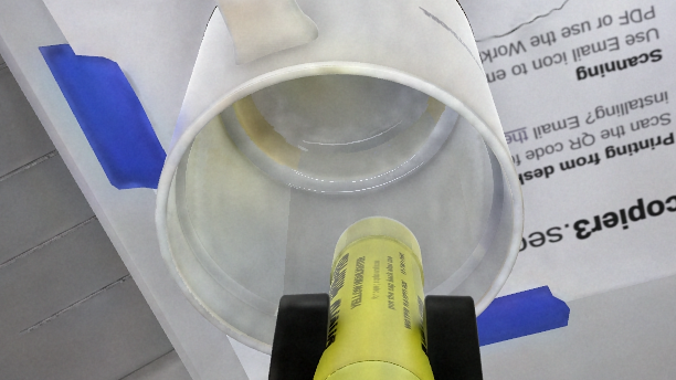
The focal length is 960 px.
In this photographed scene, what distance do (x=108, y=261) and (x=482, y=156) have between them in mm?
265

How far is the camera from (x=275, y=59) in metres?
0.212

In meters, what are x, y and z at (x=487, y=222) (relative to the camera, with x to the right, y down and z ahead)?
(0.039, 0.008, 0.246)

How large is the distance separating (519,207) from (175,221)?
0.276ft

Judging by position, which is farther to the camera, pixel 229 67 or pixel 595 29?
pixel 595 29

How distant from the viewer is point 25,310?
0.464 m

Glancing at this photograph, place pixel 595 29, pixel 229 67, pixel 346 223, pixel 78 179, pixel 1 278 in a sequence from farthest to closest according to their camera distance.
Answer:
pixel 1 278
pixel 78 179
pixel 595 29
pixel 346 223
pixel 229 67

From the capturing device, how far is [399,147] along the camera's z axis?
31.4 cm

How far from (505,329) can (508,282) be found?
2.5 cm

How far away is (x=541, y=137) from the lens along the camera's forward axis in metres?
0.347

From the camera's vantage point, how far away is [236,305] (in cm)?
25.3

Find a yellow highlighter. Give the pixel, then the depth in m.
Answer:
(375, 323), 0.127 m

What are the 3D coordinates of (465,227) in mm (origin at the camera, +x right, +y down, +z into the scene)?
(35, 10, 262)

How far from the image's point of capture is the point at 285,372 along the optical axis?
12.4 cm

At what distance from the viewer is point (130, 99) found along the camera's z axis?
337mm

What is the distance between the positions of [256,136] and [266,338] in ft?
0.265

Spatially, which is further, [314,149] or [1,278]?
[1,278]

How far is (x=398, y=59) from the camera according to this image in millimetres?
212
